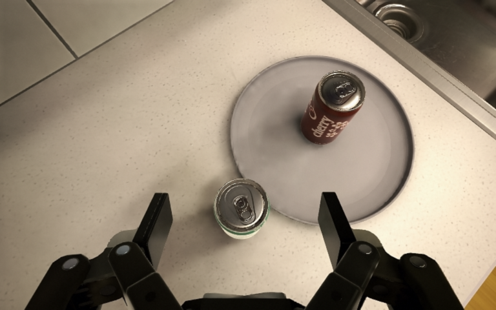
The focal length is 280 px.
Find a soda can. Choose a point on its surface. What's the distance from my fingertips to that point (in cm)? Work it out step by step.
Where the fingertips would meet: at (245, 191), depth ~ 17.0 cm
Soda can: at (331, 107), depth ~ 31.0 cm
Forward = object depth - fingertip depth = 31.0 - 17.0 = 14.0 cm
Right of the fingertips ~ 9.4 cm
Down from the fingertips ~ -7.5 cm
Distance = sqrt(forward**2 + right**2 + down**2) = sqrt(14.0**2 + 9.4**2 + (-7.5)**2) = 18.5 cm
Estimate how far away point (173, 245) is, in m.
0.361
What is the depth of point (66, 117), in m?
0.416
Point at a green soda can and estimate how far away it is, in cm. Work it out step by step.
Pixel: (240, 209)
Opposite edges: (221, 187), (261, 227)
Size in pixels = sqrt((261 - 221)**2 + (227 - 187)**2) = 57 px
Real size ~ 5.6 cm
Distance = focal length * real size / size in pixels = 280 * 5.6 / 57 = 27.5 cm
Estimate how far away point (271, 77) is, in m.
0.441
